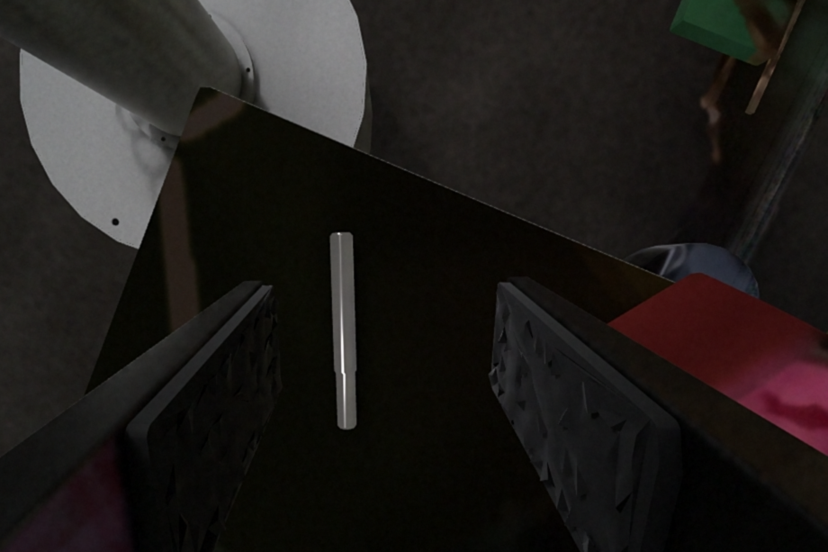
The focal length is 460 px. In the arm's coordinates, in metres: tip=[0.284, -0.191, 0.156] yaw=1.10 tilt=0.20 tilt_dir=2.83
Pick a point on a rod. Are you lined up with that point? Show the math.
Rod: at (340, 288)
Spot straight below the gripper: (388, 296)
Error right in the image ≈ -0.020 m
Error up in the image ≈ 0.004 m
Image right, in the arm's axes = (cos(yaw), sin(yaw)) = (cos(1.10), sin(1.10)) = (0.454, 0.891)
Image up, in the arm's axes = (-sin(yaw), cos(yaw)) = (-0.891, 0.454)
Move = error right × image right + error up × image up = -0.020 × (0.454, 0.891) + 0.004 × (-0.891, 0.454) = (-0.013, -0.016) m
New position = tip + move = (0.284, -0.191) + (-0.013, -0.016) = (0.271, -0.207) m
Length of the move = √((-0.013)² + (-0.016)²) = 0.021 m
Lined up (within 0.02 m)? 0.021 ≥ 0.02, so no
